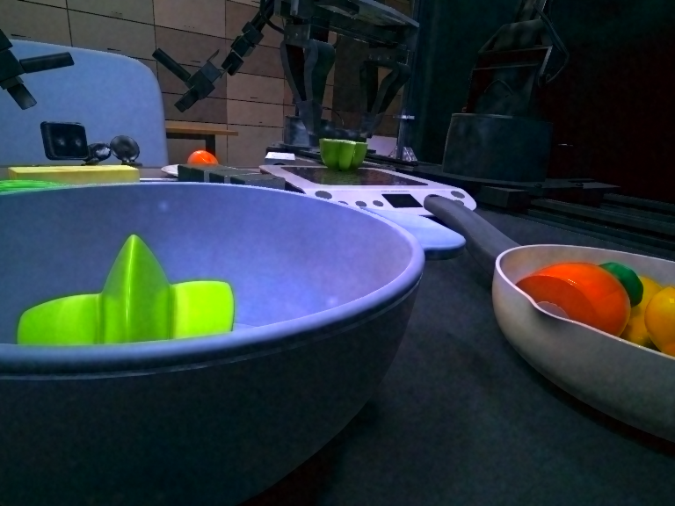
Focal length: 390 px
<question>Depth estimate for the green star-shaped toy at (336, 160), please.</question>
<answer>approximately 38.6 cm</answer>
<question>If you measured straight from the point at (287, 460) to the green star-shaped toy at (336, 160) with a ruler, what would you get?</question>
<answer>approximately 34.3 cm</answer>
<question>Checking: how far is the point at (279, 12) from my camera right now?</question>
<answer>approximately 31.7 cm</answer>
<question>How far does the point at (287, 460) lie from the point of view of this shot?</question>
<answer>approximately 6.9 cm</answer>
<question>Which of these is closer to the viewer: the point at (69, 258) or the point at (629, 106)?</question>
<answer>the point at (69, 258)</answer>
<question>Is distance camera to the point at (648, 71) smaller than 23 cm? True or false?</question>
<answer>false</answer>
<question>what is distance of the point at (484, 73) to the camera</question>
<answer>approximately 49.5 cm</answer>
<question>What's the z-distance of the point at (649, 203) from the camera?</question>
<answer>approximately 48.1 cm</answer>
